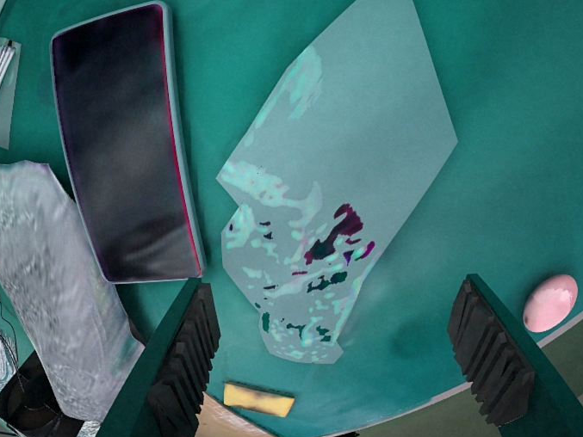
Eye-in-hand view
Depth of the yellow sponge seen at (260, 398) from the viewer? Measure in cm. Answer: approximately 24.8 centimeters
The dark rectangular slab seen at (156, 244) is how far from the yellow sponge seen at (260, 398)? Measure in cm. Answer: approximately 17.5 centimeters
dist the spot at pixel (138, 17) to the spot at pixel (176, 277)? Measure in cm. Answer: approximately 15.2 centimeters
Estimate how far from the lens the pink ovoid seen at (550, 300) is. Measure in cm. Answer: approximately 15.5 centimeters
